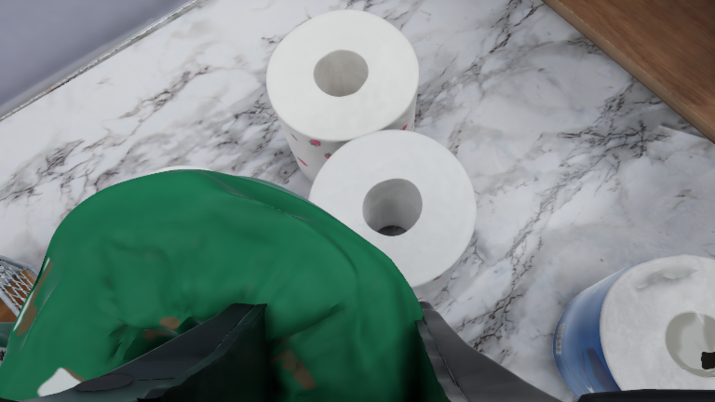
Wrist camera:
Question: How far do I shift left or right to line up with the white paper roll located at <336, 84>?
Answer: 23 mm left or so.

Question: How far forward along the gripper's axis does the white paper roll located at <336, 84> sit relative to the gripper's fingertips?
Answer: Still 287 mm.

